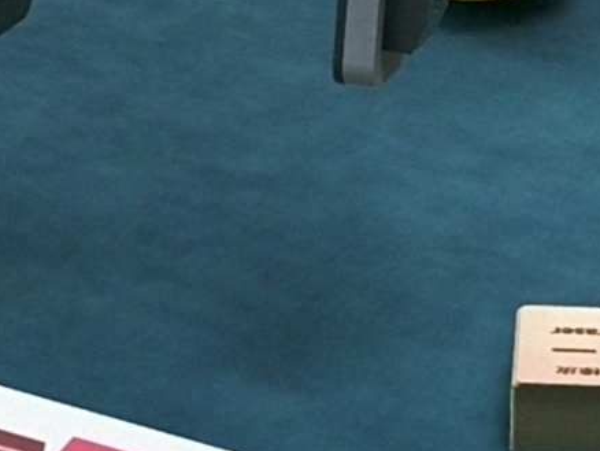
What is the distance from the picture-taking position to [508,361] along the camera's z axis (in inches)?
27.45

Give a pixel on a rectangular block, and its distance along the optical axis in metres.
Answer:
(597, 372), 0.668 metres

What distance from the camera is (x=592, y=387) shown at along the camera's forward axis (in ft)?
2.181

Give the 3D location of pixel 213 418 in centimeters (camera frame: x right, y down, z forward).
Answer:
(-1.5, 3.2, 68.3)

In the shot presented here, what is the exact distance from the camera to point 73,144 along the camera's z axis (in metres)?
0.761

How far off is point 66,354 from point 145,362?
0.55 inches

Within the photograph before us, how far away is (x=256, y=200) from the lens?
74.3 cm

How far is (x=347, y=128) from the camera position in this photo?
2.512 ft

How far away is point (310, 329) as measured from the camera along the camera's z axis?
706 millimetres

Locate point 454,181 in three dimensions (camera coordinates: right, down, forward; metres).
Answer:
(0.028, -0.008, 0.749)

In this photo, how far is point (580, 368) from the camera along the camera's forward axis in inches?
26.34

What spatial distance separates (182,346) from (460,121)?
0.092 m

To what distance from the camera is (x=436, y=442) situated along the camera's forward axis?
2.220 feet
